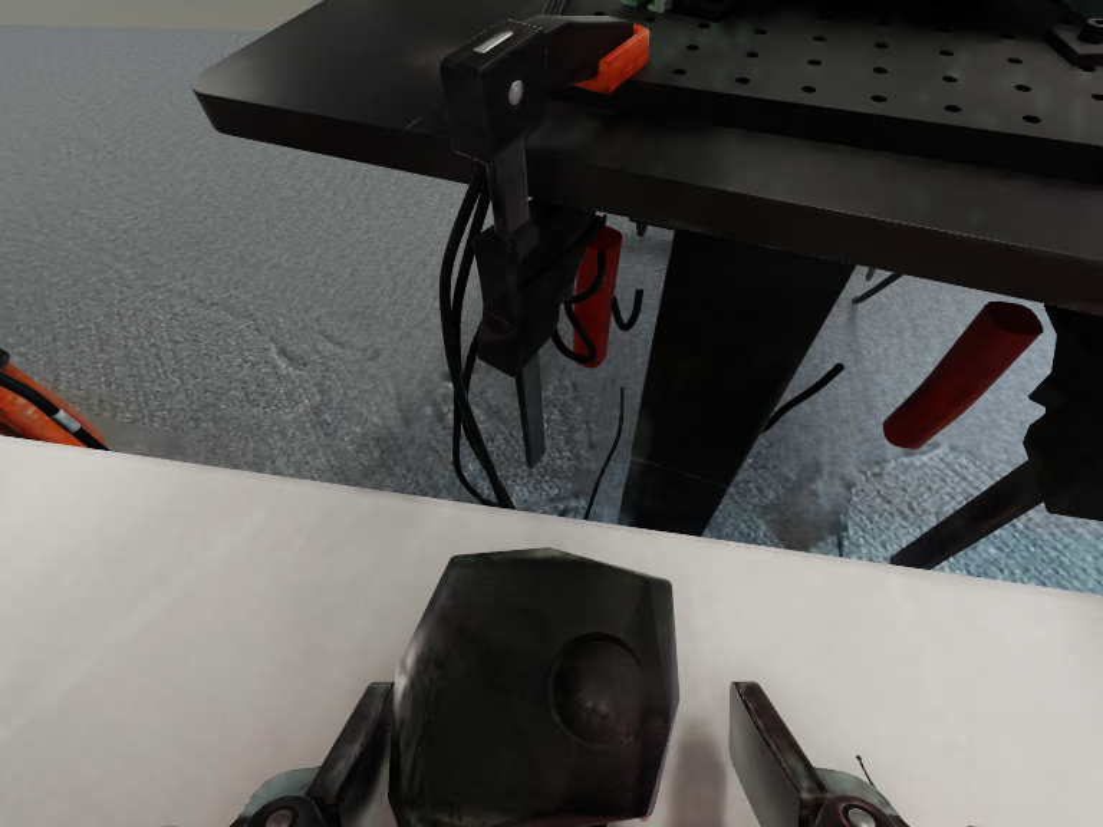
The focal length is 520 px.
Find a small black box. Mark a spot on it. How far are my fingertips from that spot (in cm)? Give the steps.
Where the fingertips would meet: at (560, 682), depth ≈ 14.7 cm
Small black box: at (503, 743), depth ≈ 10.4 cm
Forward = object depth - fingertip depth = 10.4 - 14.7 = -4.3 cm
Right of the fingertips ≈ -1.2 cm
Down from the fingertips ≈ -1.0 cm
Total distance = √(forward² + right² + down²) = √((-4.3)² + (-1.2)² + (-1.0)²) = 4.6 cm
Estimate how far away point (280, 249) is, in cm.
148.8
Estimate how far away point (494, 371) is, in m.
1.19
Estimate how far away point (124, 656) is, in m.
0.17
